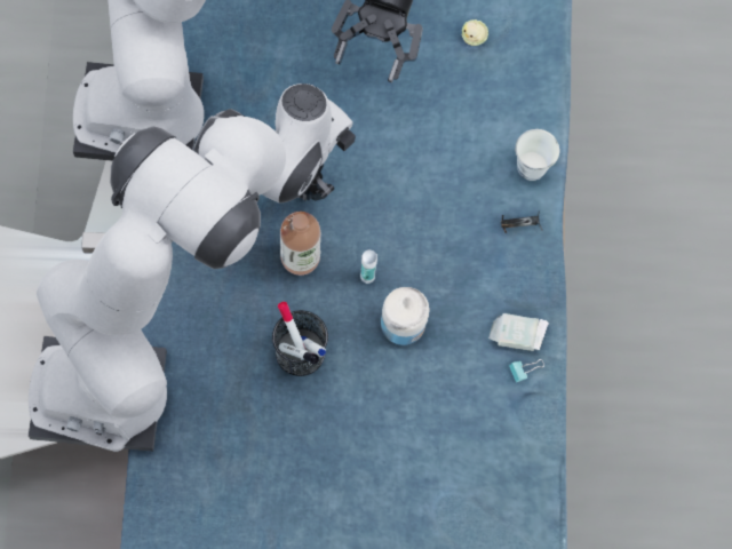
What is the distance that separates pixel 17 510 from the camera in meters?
3.539

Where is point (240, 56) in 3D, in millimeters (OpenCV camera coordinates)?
(-222, -386, 3065)

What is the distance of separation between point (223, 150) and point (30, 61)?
166.9cm

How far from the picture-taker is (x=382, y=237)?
2966mm

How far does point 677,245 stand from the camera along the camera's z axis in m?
3.772

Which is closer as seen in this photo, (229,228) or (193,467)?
(229,228)

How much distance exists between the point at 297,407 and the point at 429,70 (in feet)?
2.154

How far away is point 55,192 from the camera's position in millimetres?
3762

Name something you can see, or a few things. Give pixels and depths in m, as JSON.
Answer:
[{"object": "white cup", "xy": [534, 161], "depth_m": 3.013}, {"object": "pale green pack", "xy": [525, 333], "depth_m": 2.893}, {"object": "amber drink bottle", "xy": [299, 225], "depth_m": 2.771}]

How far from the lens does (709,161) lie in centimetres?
383.8

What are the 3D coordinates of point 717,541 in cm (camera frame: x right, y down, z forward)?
(72.4, 55.0, 356.7)

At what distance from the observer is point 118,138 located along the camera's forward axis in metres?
2.922

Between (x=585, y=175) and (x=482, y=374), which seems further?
(x=585, y=175)

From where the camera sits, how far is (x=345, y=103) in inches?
119.81

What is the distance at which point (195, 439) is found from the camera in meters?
2.842

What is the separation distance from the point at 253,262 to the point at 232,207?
68.0cm

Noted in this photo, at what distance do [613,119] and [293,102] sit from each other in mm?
1396

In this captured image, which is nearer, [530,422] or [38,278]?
[530,422]
